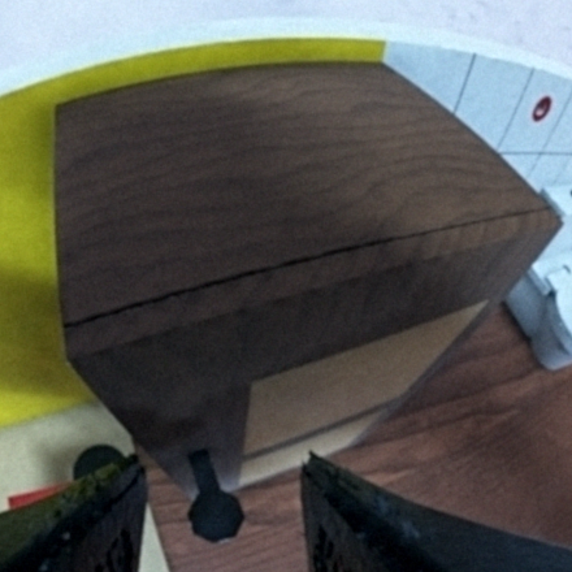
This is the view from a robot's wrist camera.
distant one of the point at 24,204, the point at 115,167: The point at 24,204.
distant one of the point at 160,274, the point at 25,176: The point at 25,176.
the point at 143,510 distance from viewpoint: 0.067 m.
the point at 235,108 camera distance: 0.081 m.
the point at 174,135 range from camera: 0.073 m.
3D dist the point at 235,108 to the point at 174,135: 0.017 m.
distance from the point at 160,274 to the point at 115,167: 0.029 m.
